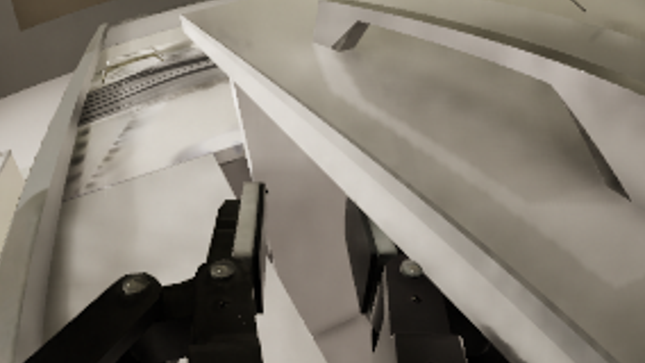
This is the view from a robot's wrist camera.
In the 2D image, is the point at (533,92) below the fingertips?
no

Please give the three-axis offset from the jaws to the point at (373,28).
4.1cm right; 4.0cm up; 10.3cm forward

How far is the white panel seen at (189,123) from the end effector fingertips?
roughly 43.2cm

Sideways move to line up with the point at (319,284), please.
4.4cm right

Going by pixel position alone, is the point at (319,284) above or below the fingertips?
below

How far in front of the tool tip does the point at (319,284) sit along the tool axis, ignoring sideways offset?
roughly 28.8cm

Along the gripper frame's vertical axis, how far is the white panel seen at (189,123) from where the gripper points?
13.3cm down

